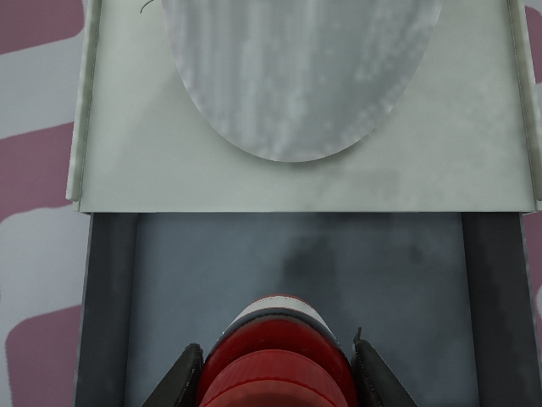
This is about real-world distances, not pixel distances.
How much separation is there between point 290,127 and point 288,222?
0.416 ft

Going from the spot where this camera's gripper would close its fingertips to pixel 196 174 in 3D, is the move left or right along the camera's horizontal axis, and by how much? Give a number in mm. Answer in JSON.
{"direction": "left", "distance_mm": 41}

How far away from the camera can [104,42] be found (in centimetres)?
19.9

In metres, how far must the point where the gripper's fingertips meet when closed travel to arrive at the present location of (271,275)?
0.134

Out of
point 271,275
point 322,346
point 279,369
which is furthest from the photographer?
point 271,275

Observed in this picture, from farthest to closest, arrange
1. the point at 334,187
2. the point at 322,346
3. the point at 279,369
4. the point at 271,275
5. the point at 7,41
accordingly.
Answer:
the point at 7,41 > the point at 271,275 > the point at 334,187 > the point at 322,346 > the point at 279,369

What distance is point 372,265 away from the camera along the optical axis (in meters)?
0.232

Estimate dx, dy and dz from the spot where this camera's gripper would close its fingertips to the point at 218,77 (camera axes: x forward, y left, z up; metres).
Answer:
(0.008, 0.018, 0.083)

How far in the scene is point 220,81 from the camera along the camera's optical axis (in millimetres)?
109

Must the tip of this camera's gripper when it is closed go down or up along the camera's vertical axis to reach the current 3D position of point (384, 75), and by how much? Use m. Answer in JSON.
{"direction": "up", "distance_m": 0.083}

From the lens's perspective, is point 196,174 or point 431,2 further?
point 196,174

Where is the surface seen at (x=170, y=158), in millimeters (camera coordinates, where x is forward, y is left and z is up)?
(185, 54, 24)

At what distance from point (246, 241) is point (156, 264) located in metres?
0.064

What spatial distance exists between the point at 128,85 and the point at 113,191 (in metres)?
0.061

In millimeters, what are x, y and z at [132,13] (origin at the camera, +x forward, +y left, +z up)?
(202, 82, 112)

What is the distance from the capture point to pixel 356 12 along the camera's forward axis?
79 millimetres

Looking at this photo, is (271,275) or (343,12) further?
(271,275)

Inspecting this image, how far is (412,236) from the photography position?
0.772 feet

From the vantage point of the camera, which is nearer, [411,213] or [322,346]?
[322,346]

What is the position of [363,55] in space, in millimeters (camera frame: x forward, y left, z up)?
(92, -25, 40)

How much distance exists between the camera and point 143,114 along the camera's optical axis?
190 millimetres

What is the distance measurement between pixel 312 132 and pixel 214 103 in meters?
0.037

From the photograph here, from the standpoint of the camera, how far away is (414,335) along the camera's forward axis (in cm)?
22.4

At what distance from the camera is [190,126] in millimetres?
188

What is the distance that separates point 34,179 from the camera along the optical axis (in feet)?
0.845

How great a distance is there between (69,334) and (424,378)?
23.9cm

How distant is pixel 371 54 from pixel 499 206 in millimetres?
129
